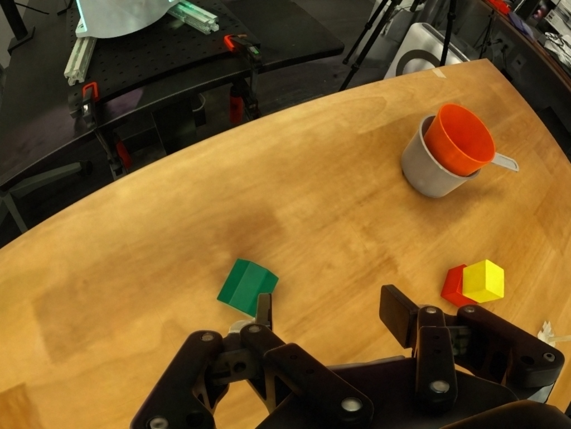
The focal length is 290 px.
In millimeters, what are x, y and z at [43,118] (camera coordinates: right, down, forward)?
(-362, -144, 313)

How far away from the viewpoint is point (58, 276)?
0.221 m

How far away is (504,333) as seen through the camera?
85 millimetres

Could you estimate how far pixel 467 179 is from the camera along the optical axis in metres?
0.260

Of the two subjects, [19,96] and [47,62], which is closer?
[19,96]

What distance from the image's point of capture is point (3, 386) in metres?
0.160

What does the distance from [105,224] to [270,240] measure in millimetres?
165

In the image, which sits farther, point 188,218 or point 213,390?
point 188,218

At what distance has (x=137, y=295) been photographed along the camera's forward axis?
0.756ft

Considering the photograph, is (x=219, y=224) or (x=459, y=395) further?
(x=219, y=224)

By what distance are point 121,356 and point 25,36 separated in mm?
706

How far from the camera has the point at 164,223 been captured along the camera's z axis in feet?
0.854

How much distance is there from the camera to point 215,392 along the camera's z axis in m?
0.098

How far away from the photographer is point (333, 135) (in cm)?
32.9

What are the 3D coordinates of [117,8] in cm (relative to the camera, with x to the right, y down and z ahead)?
(-24.1, -29.7, 29.7)

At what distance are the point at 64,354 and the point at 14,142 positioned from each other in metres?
0.325

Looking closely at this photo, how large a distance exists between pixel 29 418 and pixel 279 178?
0.372 metres
